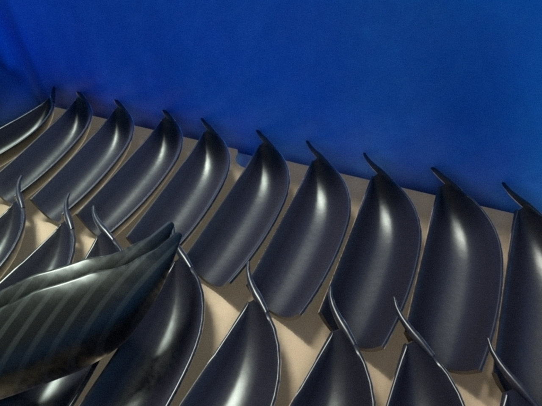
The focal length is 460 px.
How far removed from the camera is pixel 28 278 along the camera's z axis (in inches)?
6.64

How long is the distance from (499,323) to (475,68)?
0.366ft

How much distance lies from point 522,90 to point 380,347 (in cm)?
12.9

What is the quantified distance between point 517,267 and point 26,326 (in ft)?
0.680

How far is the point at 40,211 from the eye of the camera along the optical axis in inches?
10.71

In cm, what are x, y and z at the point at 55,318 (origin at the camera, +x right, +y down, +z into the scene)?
(-7.6, 4.1, 16.2)

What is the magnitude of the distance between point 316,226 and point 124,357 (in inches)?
4.48

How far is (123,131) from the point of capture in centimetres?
31.2

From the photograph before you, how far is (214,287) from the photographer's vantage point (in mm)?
221

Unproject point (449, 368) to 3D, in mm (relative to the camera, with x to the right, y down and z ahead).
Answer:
(71, 66, 183)

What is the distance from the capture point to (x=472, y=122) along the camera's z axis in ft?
0.731

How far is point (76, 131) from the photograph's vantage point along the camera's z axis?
12.66 inches

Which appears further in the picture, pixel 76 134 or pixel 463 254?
pixel 76 134

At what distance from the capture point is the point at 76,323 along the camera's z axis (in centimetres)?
16.3

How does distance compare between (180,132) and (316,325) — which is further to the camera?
(180,132)

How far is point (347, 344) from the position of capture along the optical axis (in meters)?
0.184

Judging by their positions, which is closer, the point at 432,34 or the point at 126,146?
the point at 432,34

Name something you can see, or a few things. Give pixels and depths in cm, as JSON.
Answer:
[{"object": "dark navy curved shell", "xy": [238, 358], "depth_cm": 19.3}]
